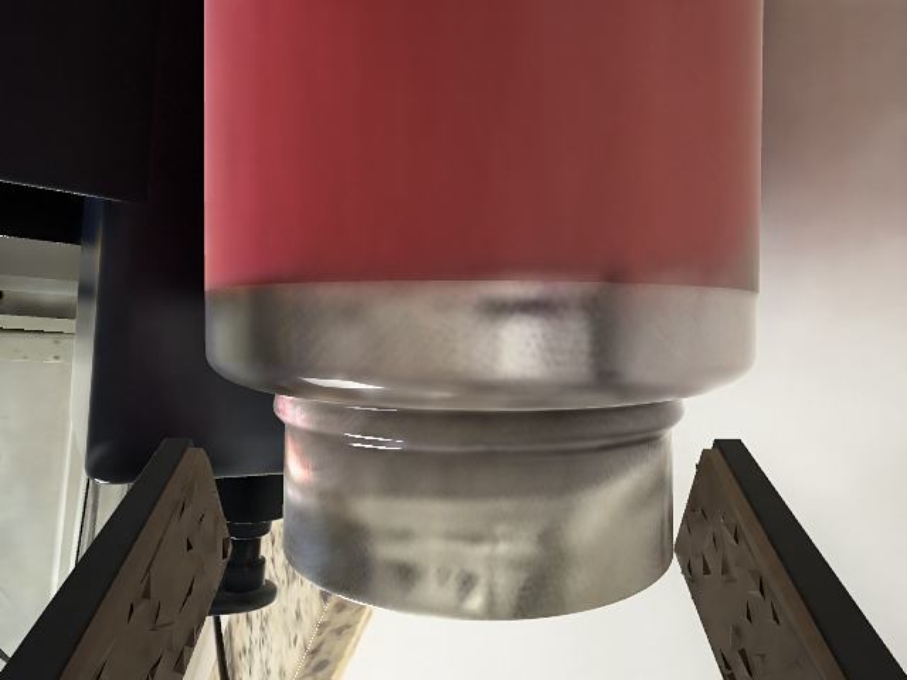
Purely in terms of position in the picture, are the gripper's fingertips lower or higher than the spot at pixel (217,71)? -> lower
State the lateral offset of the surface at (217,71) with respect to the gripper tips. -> 3.1 cm left
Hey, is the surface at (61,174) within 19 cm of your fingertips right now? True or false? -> true
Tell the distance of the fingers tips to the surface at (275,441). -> 4.9 cm
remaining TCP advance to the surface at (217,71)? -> 1.3 cm
